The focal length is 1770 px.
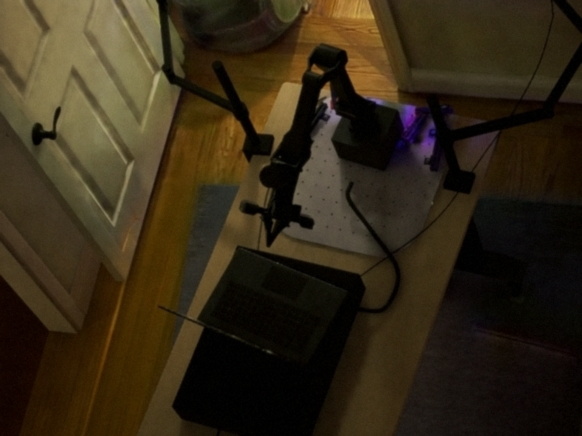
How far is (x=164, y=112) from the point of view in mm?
6007

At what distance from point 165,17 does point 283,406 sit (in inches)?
46.91

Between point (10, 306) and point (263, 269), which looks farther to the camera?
point (10, 306)

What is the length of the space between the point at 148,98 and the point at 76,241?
0.55 metres

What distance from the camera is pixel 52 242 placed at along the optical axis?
5.57 m

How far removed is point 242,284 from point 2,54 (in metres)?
0.94

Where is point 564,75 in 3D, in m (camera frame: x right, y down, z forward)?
(0.696, -0.364, 4.505)

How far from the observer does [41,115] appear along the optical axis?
16.762ft

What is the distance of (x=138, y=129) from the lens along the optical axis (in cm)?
580.1

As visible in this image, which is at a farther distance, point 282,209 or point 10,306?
point 10,306

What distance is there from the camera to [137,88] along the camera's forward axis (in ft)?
18.91

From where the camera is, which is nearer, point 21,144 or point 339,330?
point 339,330

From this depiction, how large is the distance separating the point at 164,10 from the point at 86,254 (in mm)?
1138

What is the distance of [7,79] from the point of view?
4.89 m

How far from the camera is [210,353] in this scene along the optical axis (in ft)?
15.03

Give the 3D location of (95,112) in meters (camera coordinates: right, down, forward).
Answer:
(-0.606, -0.328, 5.490)

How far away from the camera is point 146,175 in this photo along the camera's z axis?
590.8 centimetres
